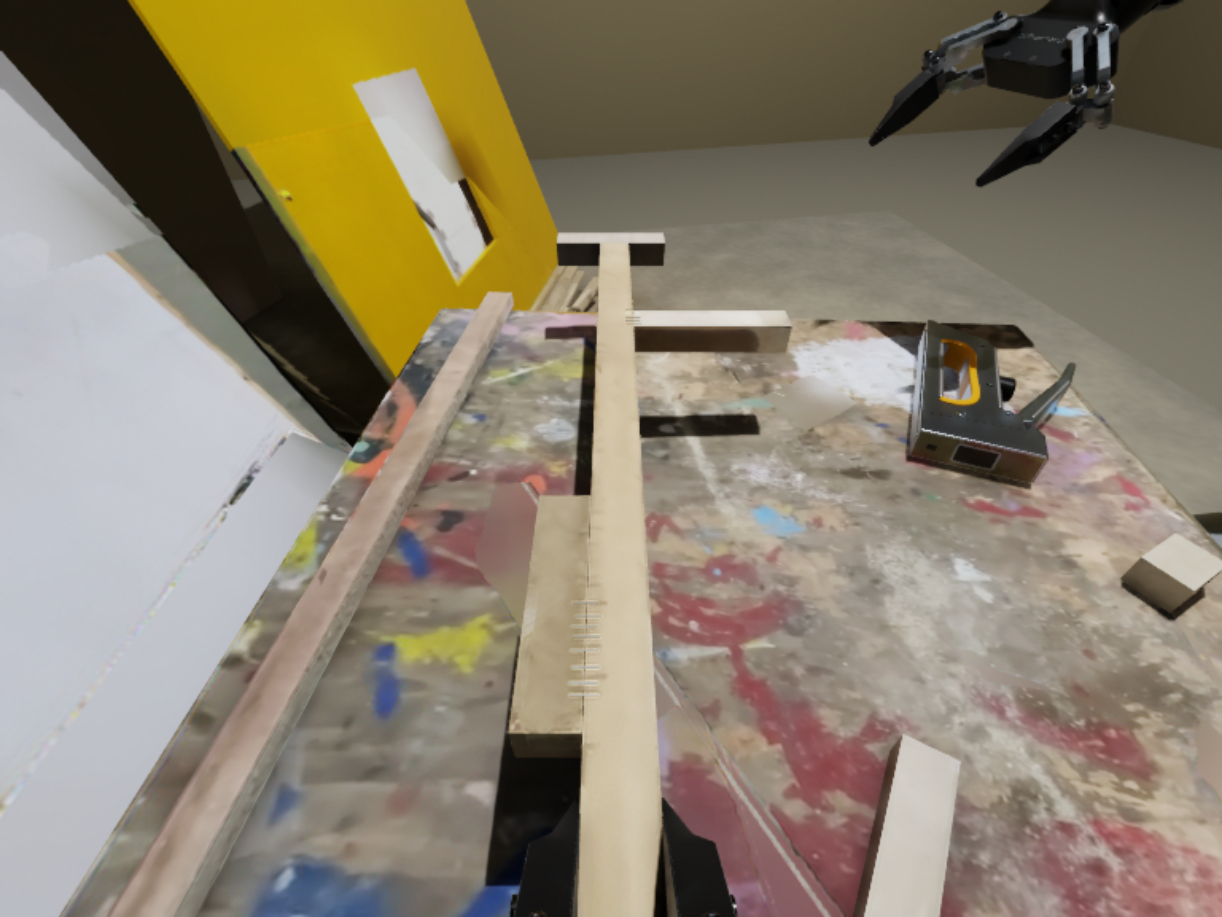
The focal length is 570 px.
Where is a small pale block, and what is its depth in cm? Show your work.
Position in the image: (1178, 570)
Endpoints: (1147, 598), (1199, 546)
Apparent size = sqrt((1199 - 1147)**2 + (598 - 546)**2) = 74 px
Real size ~ 4.0 cm
Depth = focal length * real size / apparent size = 570 * 4.0 / 74 = 30.8 cm
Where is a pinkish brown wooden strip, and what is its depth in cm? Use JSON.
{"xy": [150, 893], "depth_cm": 21.2}
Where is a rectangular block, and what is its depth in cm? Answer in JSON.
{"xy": [901, 823], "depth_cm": 21.7}
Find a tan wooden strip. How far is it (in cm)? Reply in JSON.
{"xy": [608, 645], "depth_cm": 20.4}
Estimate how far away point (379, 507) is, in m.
0.357
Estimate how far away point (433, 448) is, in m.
0.408
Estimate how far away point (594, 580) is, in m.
0.225
